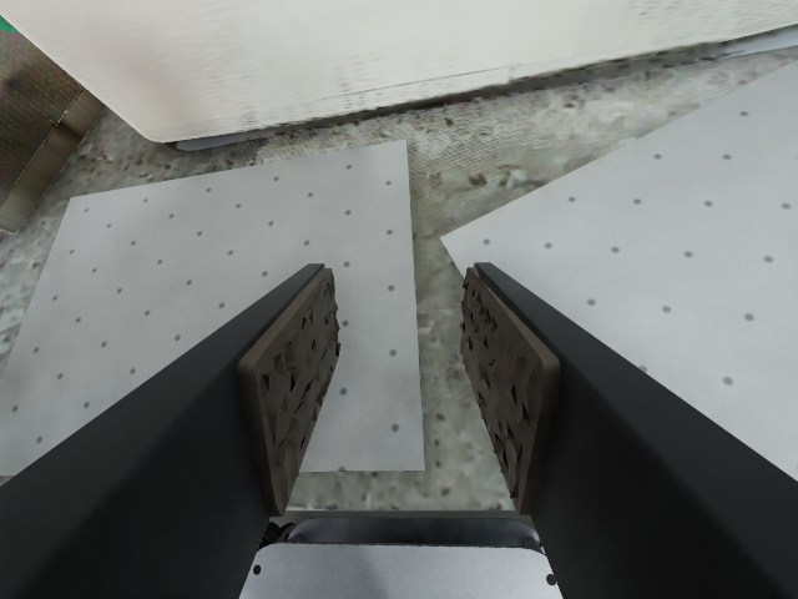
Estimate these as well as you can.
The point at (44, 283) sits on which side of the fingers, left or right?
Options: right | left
left
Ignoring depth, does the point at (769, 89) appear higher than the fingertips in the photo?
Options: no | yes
yes
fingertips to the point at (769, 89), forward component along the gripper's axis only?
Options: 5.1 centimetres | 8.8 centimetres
5.1 centimetres
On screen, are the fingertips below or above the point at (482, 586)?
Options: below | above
above
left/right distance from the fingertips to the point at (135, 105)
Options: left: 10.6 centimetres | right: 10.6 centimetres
left: 10.6 centimetres
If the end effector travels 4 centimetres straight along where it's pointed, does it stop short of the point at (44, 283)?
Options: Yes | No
Yes
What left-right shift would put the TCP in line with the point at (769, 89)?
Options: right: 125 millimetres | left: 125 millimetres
right: 125 millimetres
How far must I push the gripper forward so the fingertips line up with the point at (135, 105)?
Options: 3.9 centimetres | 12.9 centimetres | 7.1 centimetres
7.1 centimetres
